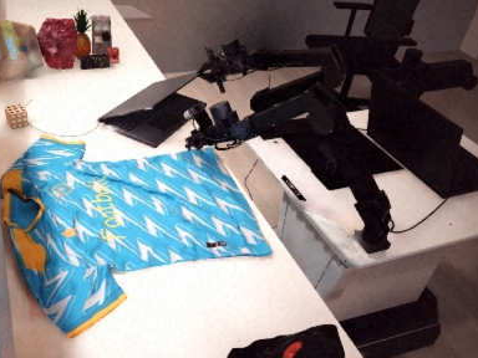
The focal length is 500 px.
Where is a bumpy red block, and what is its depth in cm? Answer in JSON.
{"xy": [62, 51], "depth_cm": 199.3}
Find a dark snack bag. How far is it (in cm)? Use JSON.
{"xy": [91, 65], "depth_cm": 205.8}
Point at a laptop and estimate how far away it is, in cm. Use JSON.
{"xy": [135, 118], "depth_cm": 175.1}
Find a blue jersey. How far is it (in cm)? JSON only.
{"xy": [60, 233], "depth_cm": 127.9}
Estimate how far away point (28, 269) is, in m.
1.147
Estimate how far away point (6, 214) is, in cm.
131.6
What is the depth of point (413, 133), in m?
1.544
